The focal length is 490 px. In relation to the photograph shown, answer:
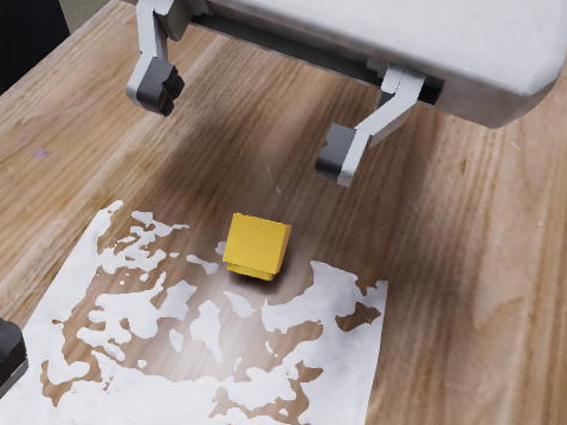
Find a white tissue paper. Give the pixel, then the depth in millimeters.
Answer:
[163,413], 250 millimeters

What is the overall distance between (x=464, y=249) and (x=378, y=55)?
0.180m

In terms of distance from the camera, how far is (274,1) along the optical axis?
0.591 ft

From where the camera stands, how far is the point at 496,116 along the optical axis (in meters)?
0.189

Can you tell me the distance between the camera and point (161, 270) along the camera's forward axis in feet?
0.965

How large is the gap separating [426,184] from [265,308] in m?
0.145

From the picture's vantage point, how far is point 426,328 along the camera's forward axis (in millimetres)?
289

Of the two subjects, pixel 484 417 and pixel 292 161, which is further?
pixel 292 161

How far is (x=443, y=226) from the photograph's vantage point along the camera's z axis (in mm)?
327

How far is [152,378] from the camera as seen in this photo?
0.857 feet

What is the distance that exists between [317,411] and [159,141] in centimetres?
20.7

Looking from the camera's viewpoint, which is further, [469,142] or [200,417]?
[469,142]

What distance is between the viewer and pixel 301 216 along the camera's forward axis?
0.322 meters

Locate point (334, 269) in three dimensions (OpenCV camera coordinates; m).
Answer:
(0.031, 0.034, 0.299)

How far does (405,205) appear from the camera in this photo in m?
0.333

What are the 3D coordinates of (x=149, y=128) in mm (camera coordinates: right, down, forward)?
(-98, -62, 352)

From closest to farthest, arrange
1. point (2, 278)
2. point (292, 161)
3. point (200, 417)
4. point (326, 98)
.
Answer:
point (200, 417)
point (2, 278)
point (292, 161)
point (326, 98)

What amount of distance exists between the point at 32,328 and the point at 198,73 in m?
0.223
